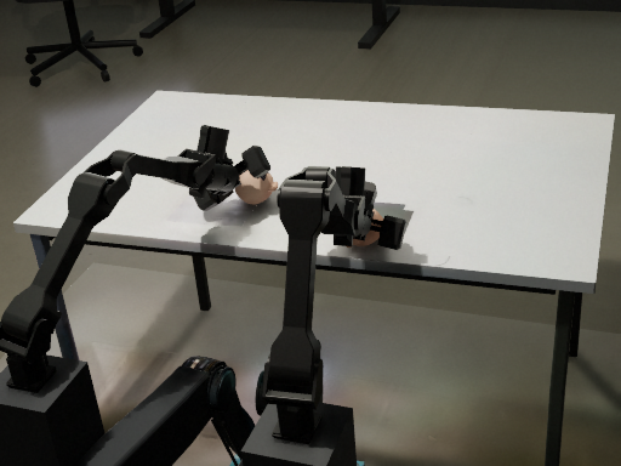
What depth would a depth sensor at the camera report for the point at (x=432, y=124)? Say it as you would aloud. two hundred forty-nine centimetres
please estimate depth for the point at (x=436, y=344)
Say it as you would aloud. two hundred ninety-one centimetres
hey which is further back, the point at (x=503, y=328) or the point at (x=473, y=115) the point at (x=503, y=328)
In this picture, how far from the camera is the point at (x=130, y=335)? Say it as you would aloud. three hundred seven centimetres
